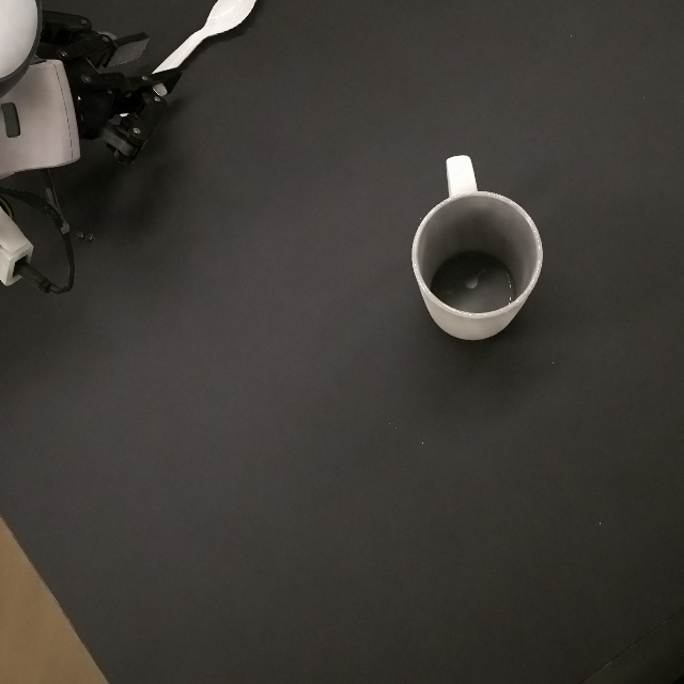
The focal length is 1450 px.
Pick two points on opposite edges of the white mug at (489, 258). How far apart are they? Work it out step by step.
Physical span ≈ 8.5 cm
Opposite edges: (417, 228), (537, 278)
Apparent span = √((537 − 417)² + (278 − 228)²) = 130 px
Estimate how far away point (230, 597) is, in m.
1.045
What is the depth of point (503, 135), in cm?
109.1
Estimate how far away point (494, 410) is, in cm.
105.6
